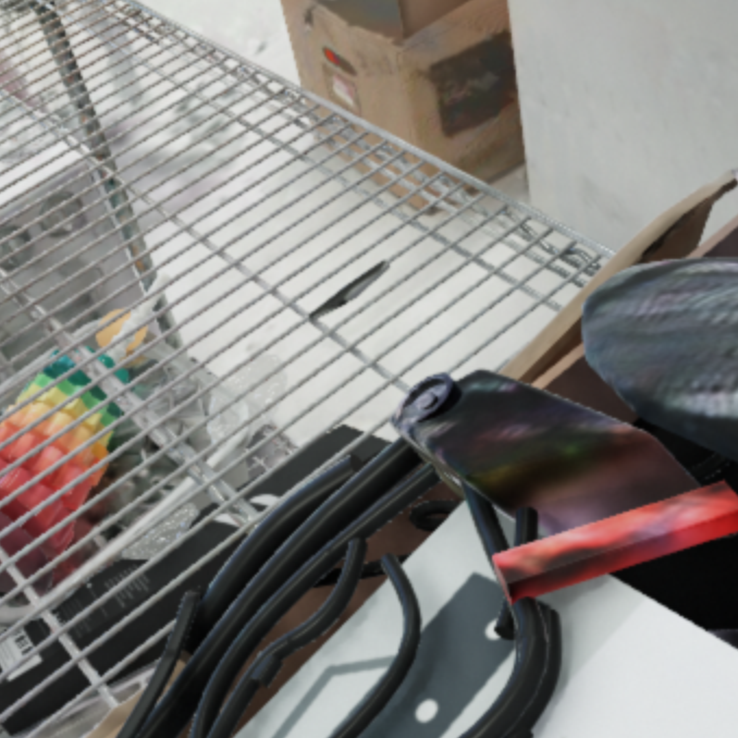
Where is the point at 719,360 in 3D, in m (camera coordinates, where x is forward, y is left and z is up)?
(0.321, -0.092, 0.003)

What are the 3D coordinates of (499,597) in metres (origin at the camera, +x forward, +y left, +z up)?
(0.286, -0.030, -0.053)

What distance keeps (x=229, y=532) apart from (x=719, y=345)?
946mm

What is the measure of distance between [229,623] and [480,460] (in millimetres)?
89

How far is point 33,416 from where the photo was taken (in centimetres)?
122.9

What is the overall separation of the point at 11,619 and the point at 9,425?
0.197m

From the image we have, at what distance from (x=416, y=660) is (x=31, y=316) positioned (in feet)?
1.949

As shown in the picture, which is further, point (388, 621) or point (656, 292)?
point (656, 292)

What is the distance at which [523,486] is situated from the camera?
0.946ft

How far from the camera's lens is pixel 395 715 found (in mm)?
279

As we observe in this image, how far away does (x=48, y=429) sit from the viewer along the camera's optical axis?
122.7 centimetres

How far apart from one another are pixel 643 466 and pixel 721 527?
0.027m

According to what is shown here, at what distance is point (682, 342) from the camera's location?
1.092 feet

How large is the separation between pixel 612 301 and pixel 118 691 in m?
0.952

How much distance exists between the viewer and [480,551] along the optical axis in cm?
30.3

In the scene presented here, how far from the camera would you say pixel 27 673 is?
116.1cm

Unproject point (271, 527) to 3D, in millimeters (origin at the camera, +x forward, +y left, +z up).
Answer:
(349, 29, -46)

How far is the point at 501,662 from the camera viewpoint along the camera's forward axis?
269 mm

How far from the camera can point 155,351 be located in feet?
4.680

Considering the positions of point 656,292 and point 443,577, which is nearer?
point 443,577
